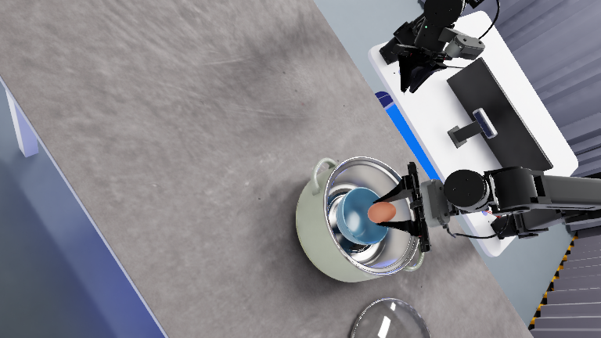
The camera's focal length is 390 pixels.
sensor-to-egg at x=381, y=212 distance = 29.8 in.
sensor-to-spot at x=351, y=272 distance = 28.9 in.
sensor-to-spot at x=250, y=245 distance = 30.0 in.
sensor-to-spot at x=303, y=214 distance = 30.4 in.
